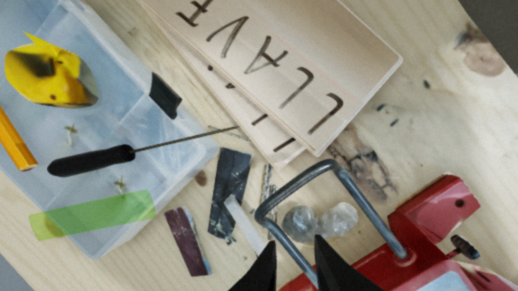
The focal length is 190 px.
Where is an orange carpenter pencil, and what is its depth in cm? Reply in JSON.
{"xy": [16, 148], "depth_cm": 20.7}
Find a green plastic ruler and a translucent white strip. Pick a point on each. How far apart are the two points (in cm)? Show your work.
Green plastic ruler: at (102, 214), depth ≈ 21.7 cm
Translucent white strip: at (234, 210), depth ≈ 23.8 cm
Offset across the image ≈ 14.3 cm
Depth offset = 23.8 - 21.7 = 2.1 cm
Distance = sqrt(offset across the image^2 + depth offset^2) = sqrt(14.3^2 + 2.1^2) = 14.5 cm
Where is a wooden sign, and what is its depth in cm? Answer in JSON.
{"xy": [259, 14], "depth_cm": 18.7}
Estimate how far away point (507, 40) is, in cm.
25.0
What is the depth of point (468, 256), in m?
0.167
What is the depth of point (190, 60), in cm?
21.4
